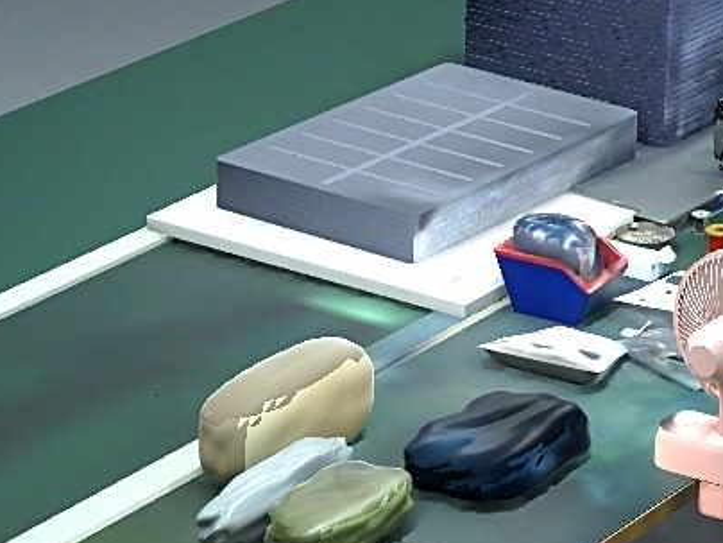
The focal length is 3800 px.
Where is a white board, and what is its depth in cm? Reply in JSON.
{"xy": [469, 289], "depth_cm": 450.5}
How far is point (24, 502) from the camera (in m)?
3.97
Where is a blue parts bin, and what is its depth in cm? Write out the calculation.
Pixel: (553, 293)
Opposite edges: (504, 286), (613, 299)
Size in pixels = sqrt((613 - 504)**2 + (299 - 286)**2) = 110 px
True size ~ 13.5 cm
Depth = focal length * true size / size in pixels = 3800 * 13.5 / 110 = 466.4 cm
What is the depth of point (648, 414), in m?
4.25
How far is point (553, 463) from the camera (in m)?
4.07
